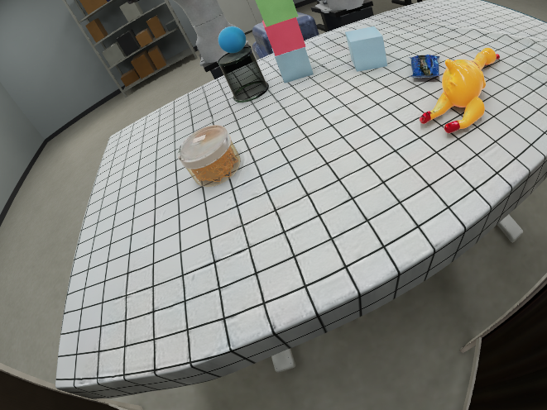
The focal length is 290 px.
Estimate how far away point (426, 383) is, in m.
0.573
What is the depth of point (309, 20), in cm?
87.4
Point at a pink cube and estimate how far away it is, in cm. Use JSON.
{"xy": [290, 38], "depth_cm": 54.6}
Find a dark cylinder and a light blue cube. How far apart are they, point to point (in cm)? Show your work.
Dark cylinder: at (236, 72), depth ≈ 57.9 cm
Light blue cube: at (362, 58), depth ≈ 51.4 cm
Offset across the image ≈ 26.0 cm
Depth offset = 57.9 − 51.4 = 6.5 cm
Total distance = √(offset across the image² + depth offset²) = √(26.0² + 6.5²) = 26.8 cm
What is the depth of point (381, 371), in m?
0.675
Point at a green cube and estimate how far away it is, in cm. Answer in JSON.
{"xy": [276, 4], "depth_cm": 49.7}
